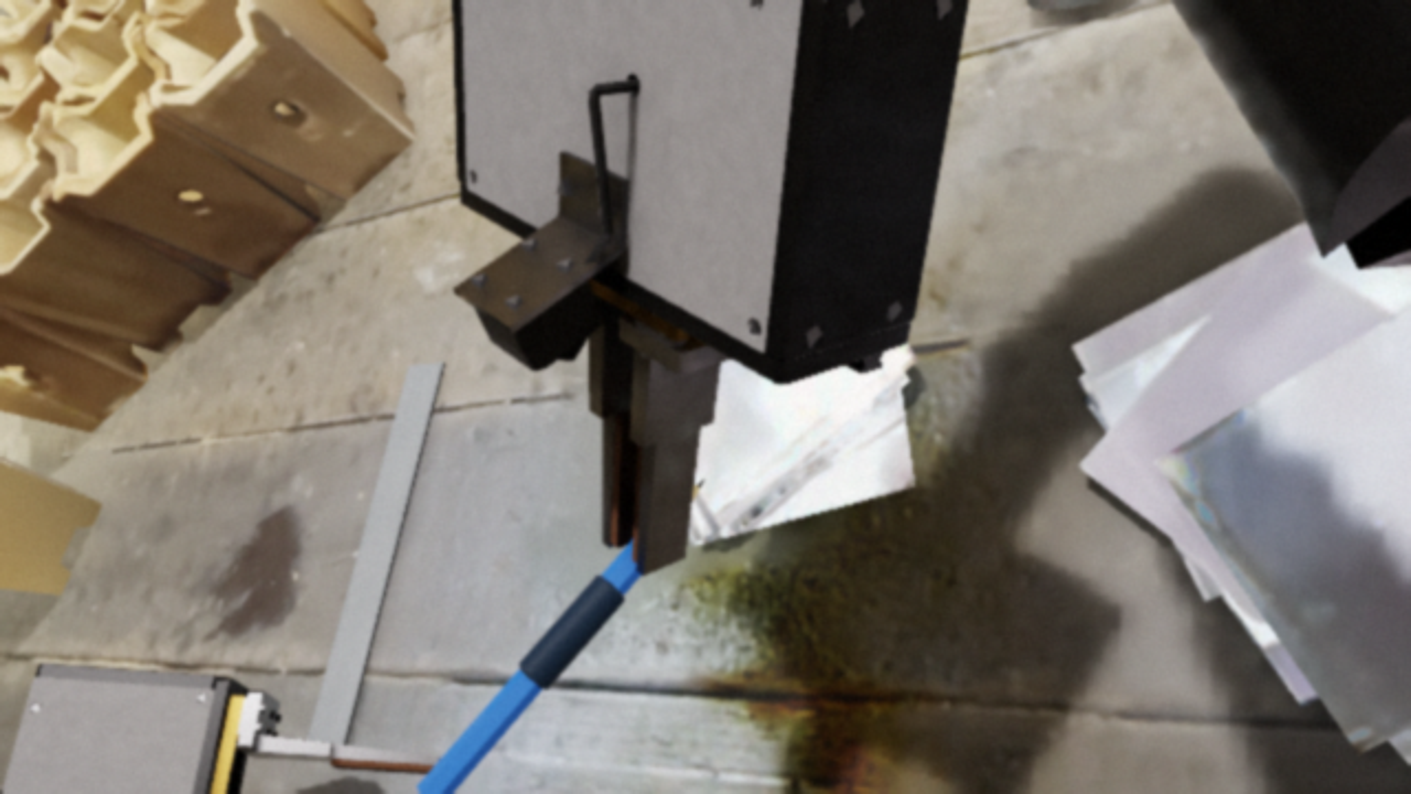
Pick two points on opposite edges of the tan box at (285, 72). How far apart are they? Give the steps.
Physical span ≈ 11.4 cm
Edges: (245, 154), (319, 6)
Span in the image = sqrt((319 - 245)^2 + (154 - 6)^2) = 165 px
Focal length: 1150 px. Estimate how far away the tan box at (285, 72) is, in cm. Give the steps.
Distance from the camera = focal length * physical span / span in the image = 1150 * 11.4 / 165 = 79.5 cm
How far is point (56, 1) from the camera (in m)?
0.929
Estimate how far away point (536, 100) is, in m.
0.297
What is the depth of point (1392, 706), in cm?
36.0
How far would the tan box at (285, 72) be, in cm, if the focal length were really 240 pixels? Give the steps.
Distance from the camera = focal length * physical span / span in the image = 240 * 11.4 / 165 = 16.6 cm
